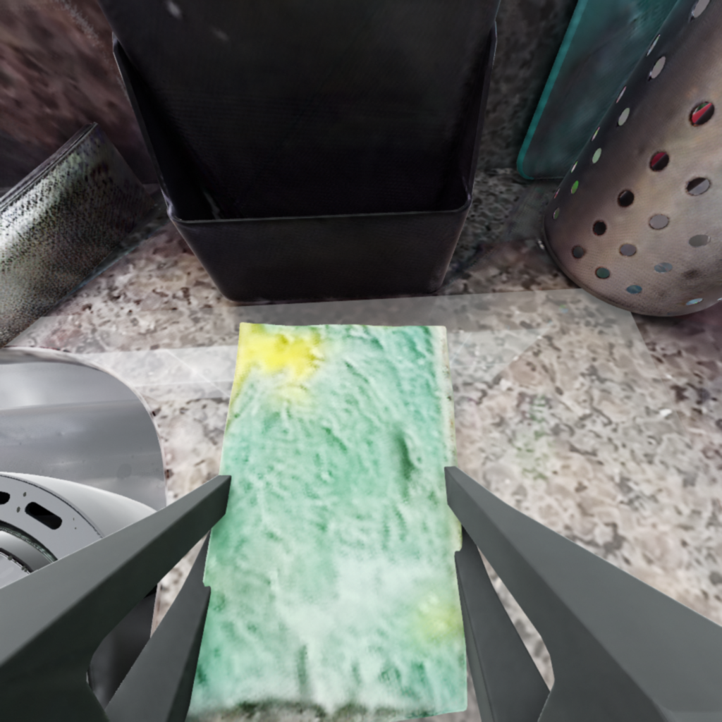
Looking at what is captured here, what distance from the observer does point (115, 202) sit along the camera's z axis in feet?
0.534

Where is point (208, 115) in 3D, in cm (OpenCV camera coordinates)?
(-5.3, -8.5, 10.8)

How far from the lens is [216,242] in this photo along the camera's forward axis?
4.78 inches

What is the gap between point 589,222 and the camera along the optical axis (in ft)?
0.461

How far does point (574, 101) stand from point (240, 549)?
9.38 inches

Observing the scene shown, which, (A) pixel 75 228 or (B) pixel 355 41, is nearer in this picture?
(B) pixel 355 41

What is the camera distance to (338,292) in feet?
0.509

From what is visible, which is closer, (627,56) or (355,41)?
(355,41)

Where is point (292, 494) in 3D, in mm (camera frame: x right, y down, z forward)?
(-20, 39, 92)

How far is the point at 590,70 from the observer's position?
145 millimetres

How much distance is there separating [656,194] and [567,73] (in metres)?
0.080

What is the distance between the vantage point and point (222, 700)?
0.244 ft

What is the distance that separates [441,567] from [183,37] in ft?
0.541

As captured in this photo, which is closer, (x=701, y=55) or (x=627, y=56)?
(x=701, y=55)

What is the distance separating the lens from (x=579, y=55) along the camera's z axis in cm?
14.0

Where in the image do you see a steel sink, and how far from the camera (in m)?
[56,357], 0.151 m

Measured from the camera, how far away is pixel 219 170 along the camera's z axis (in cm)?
12.7

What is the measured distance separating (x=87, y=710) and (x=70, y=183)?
0.608ft
